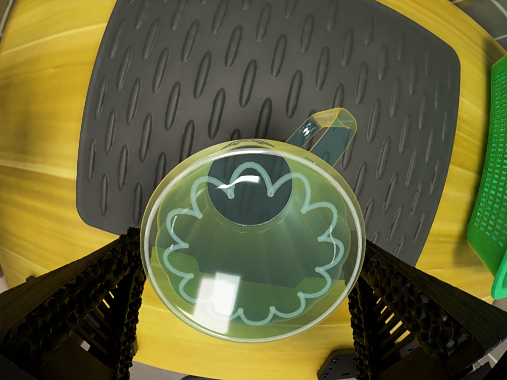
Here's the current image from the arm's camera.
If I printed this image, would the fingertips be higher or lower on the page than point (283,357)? higher
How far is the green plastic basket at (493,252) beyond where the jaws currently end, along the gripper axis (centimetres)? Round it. 2
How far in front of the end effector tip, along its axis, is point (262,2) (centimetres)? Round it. 16
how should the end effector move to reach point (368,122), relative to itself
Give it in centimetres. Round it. right by 11, then up by 3, then forward by 12
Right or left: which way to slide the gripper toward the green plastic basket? right
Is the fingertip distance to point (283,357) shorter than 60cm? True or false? true
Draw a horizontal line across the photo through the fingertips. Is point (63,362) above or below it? below
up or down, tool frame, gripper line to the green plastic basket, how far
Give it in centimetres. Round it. down by 7
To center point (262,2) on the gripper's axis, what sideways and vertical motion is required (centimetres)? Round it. right by 1, then up by 13
